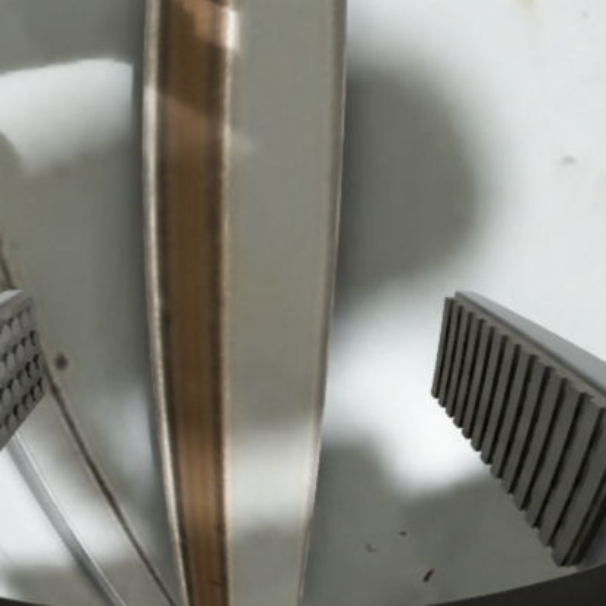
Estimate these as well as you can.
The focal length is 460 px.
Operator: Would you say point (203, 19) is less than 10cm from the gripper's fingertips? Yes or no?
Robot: Yes
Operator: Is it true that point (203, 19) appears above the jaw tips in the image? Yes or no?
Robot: Yes
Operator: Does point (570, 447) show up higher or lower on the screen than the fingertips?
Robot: Lower
